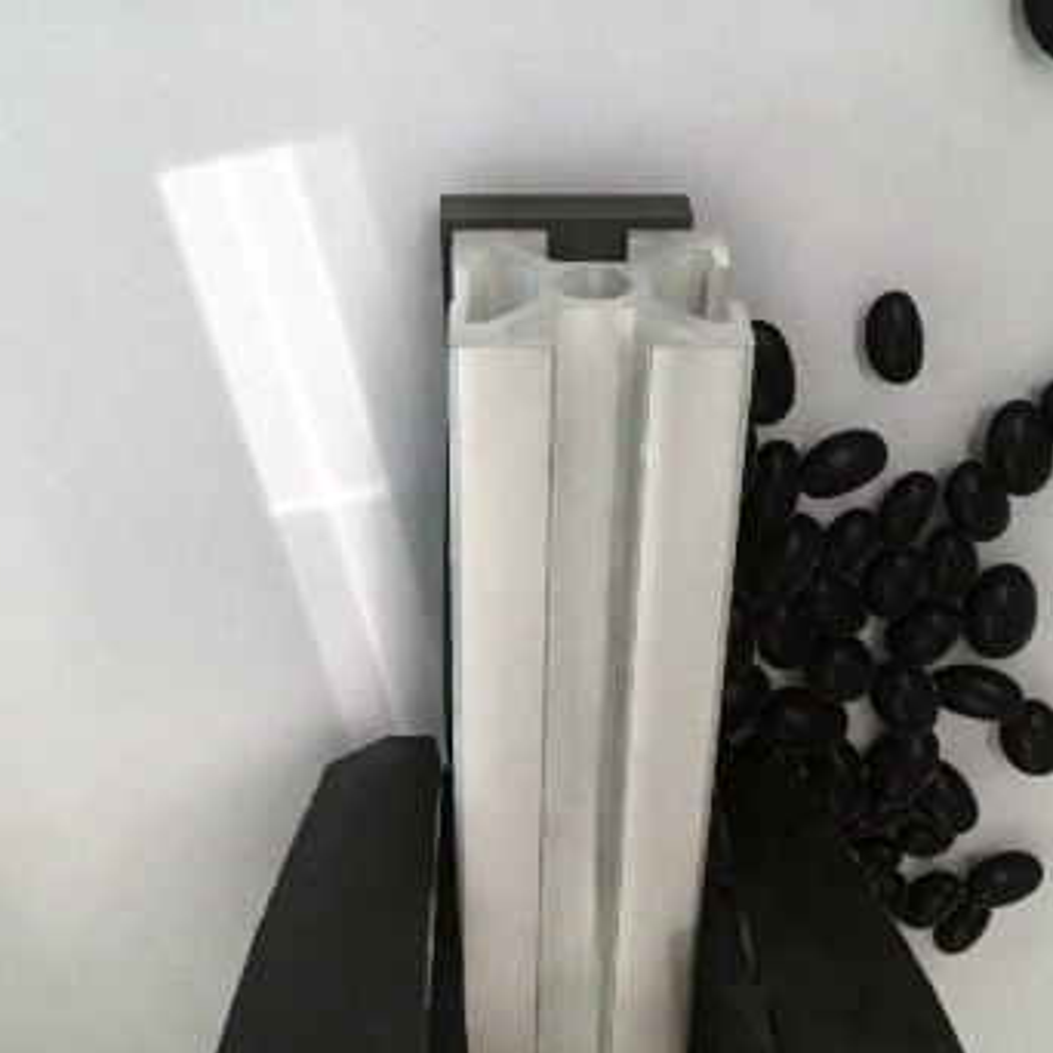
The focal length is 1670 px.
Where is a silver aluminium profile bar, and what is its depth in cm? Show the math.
Location: (552, 337)
Opposite edges: (444, 651), (726, 651)
Size in the image = 726 - 444 = 282 px
True size ≈ 2.0 cm
Distance from the camera = focal length × true size / size in the image = 1670 × 2.0 / 282 = 11.8 cm
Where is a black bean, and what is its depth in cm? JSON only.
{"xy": [897, 706], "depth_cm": 14.8}
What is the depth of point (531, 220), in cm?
12.3
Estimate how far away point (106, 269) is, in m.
0.130
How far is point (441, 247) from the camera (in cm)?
12.4
